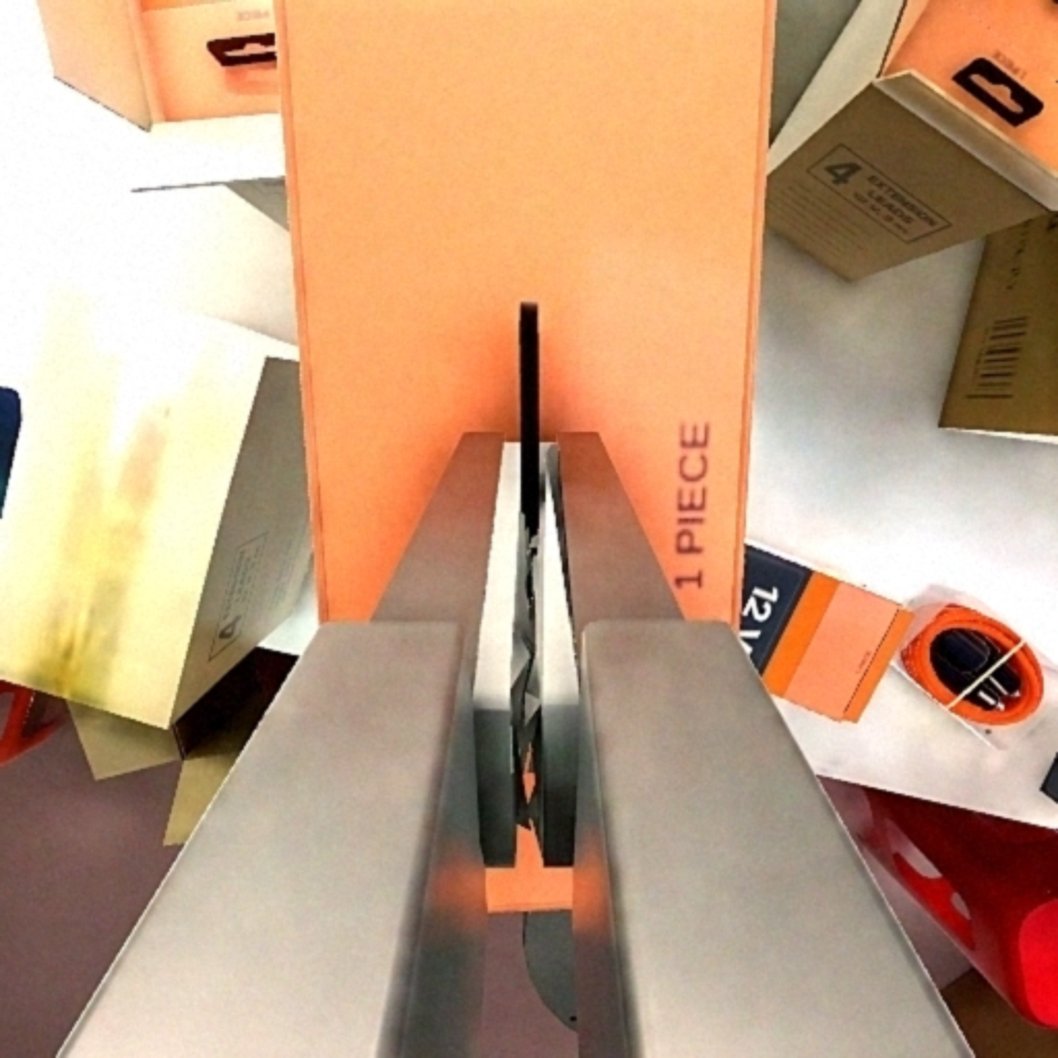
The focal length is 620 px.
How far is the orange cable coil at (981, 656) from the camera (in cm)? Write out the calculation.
True size: about 8.9 cm
Endpoints: (940, 704), (1009, 624)
Apparent size = sqrt((1009 - 940)^2 + (704 - 624)^2) = 106 px
Depth = focal length * true size / apparent size = 620 * 8.9 / 106 = 52.1 cm
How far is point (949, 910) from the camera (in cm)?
138.0
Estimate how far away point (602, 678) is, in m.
0.027
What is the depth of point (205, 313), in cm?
50.2
